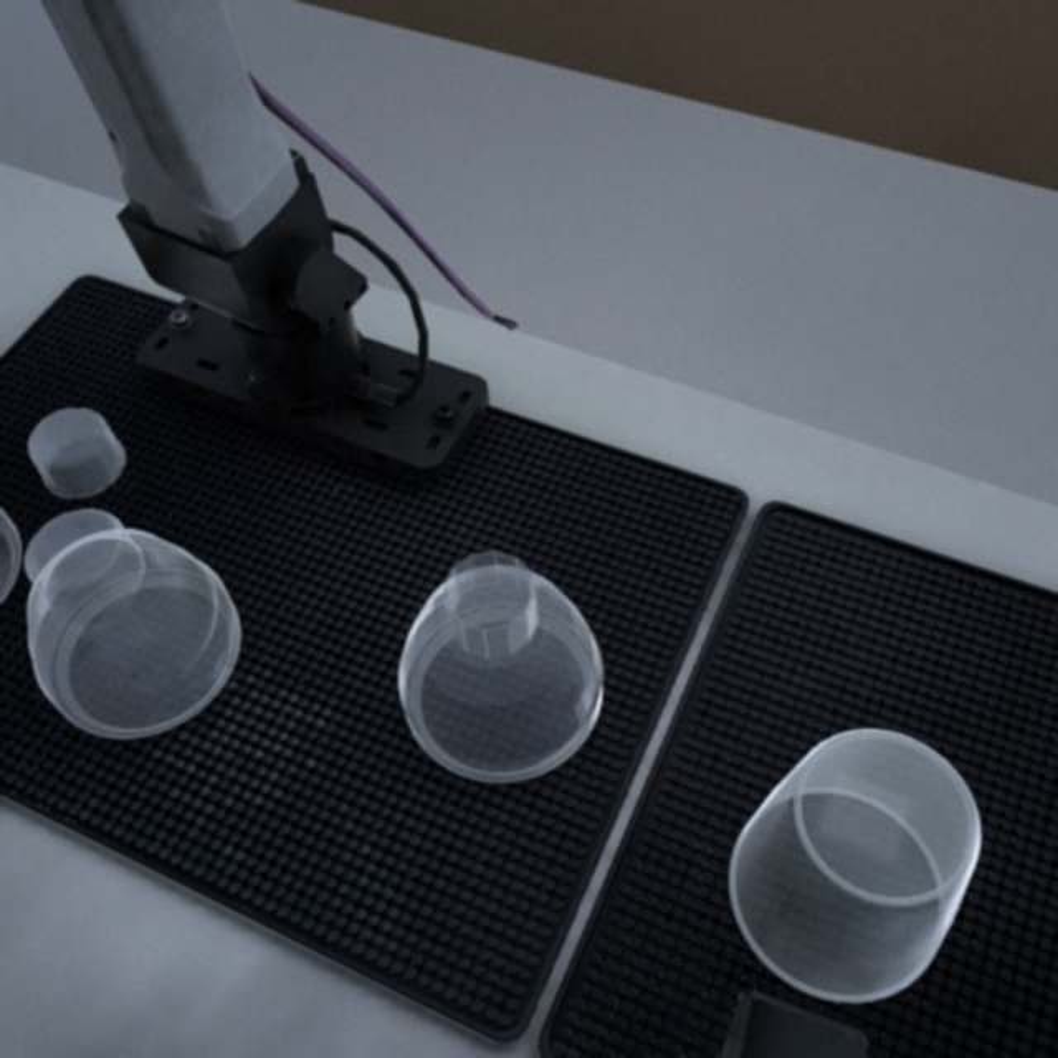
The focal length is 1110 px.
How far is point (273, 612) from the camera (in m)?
0.56
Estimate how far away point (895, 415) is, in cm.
164.8
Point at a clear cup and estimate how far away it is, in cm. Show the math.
Location: (865, 878)
Edges: (757, 812), (953, 915)
Apparent size = sqrt((953 - 757)^2 + (915 - 812)^2) = 221 px
Real size: about 7.9 cm
Distance = focal length * real size / apparent size = 1110 * 7.9 / 221 = 39.7 cm
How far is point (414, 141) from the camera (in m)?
2.06
